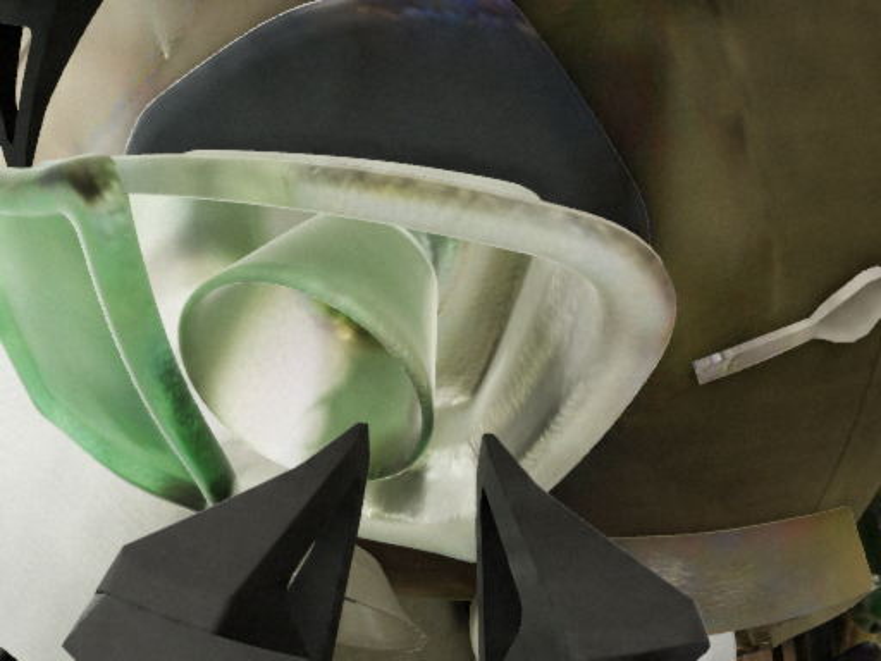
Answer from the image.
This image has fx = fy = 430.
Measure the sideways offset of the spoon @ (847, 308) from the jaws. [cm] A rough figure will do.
It comes to 18 cm to the right.
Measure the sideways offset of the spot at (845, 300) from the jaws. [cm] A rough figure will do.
It comes to 17 cm to the right.
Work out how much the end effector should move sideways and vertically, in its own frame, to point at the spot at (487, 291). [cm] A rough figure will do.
Move the gripper 2 cm to the right and 2 cm up.
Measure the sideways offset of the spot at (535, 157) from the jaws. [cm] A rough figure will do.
It comes to 3 cm to the right.
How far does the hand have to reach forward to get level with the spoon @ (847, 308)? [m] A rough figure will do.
The spoon @ (847, 308) is 0.04 m ahead.
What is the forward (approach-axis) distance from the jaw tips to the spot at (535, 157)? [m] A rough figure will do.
Estimated 0.05 m.
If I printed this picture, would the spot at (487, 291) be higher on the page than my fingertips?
Yes.
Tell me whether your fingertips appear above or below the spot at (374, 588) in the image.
The fingertips appear above the spot at (374, 588) in the image.
